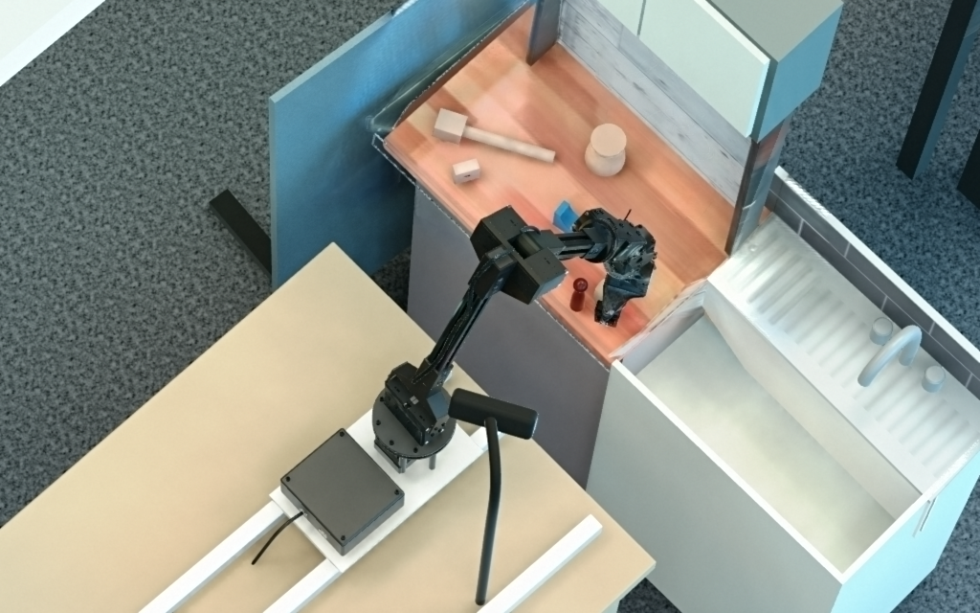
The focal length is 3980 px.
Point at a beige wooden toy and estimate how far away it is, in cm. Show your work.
Pixel: (449, 130)
Opposite edges: (435, 121), (553, 160)
Apparent span = sqrt((553 - 435)^2 + (160 - 121)^2) = 124 px
True span: about 14.2 cm
Distance from the camera = focal length * true span / apparent span = 3980 * 14.2 / 124 = 455.8 cm
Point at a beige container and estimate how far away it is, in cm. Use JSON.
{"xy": [609, 142], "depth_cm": 452.4}
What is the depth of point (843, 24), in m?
5.241
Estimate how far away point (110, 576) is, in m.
4.336
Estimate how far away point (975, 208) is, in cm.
515.2
